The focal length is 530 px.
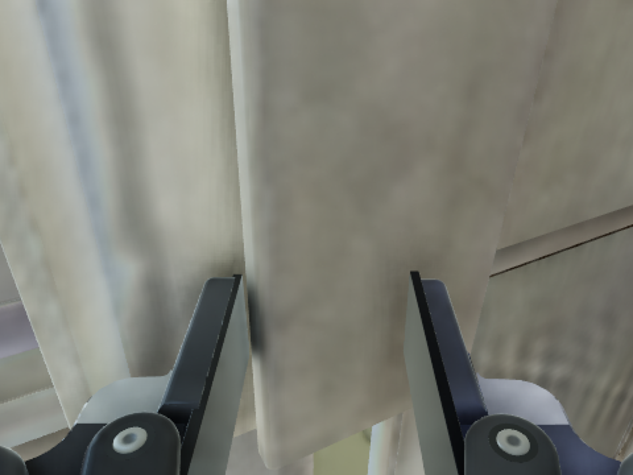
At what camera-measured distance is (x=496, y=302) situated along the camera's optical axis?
0.849ft

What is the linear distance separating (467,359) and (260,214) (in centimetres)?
4.3

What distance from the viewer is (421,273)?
0.123m

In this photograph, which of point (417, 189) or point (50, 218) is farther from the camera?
point (417, 189)

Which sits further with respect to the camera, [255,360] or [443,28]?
[255,360]

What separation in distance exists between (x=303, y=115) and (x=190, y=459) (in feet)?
0.178

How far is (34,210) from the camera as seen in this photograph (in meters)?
0.077

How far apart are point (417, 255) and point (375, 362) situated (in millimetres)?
31

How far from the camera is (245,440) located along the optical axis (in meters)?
0.227

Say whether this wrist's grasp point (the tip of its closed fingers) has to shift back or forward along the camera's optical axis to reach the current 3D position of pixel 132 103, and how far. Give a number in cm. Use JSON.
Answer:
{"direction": "back", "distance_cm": 2.7}

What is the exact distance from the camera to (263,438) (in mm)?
132

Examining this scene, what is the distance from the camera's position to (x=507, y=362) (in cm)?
29.4

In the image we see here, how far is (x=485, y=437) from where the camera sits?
6.9 centimetres

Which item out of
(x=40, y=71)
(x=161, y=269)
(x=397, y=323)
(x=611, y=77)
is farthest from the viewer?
(x=611, y=77)

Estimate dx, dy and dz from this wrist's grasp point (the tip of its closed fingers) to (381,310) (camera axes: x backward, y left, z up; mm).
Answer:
(-8, -13, 0)

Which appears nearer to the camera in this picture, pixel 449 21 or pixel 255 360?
pixel 449 21

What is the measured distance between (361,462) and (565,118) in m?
0.715

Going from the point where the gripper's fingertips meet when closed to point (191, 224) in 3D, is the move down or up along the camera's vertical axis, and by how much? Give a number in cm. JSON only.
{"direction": "up", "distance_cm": 1.9}

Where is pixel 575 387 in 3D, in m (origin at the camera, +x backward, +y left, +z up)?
(-0.357, -0.176, -0.102)

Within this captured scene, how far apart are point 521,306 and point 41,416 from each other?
0.219 metres

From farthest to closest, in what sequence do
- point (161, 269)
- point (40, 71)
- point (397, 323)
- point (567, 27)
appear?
1. point (567, 27)
2. point (397, 323)
3. point (161, 269)
4. point (40, 71)

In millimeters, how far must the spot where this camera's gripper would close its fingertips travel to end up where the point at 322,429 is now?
39

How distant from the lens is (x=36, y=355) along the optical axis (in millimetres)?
174

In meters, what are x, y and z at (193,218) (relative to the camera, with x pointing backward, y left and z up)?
(-0.104, 0.024, 0.004)

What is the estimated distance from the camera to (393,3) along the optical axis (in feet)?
0.279

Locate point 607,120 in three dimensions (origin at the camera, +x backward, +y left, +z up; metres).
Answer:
(-0.212, -0.118, 0.047)

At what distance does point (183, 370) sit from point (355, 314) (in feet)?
0.151
